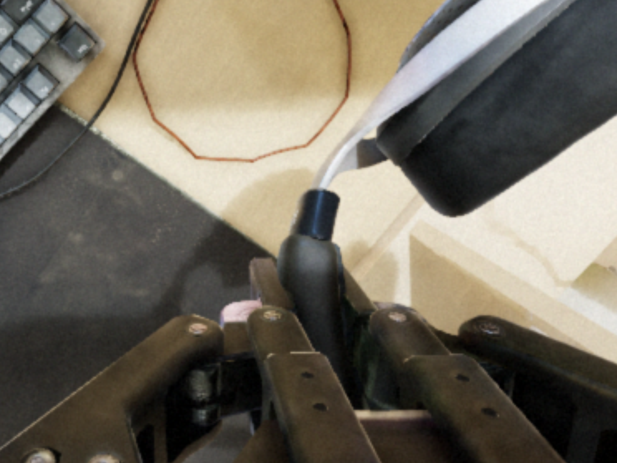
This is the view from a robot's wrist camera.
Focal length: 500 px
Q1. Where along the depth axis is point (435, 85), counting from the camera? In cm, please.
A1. 15.6 cm

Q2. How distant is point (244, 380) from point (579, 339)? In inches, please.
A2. 13.1 in

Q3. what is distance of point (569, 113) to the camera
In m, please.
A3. 0.148 m

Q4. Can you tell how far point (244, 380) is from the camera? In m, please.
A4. 0.118 m

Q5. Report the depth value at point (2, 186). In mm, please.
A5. 341 mm

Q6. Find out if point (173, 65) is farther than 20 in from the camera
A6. Nope

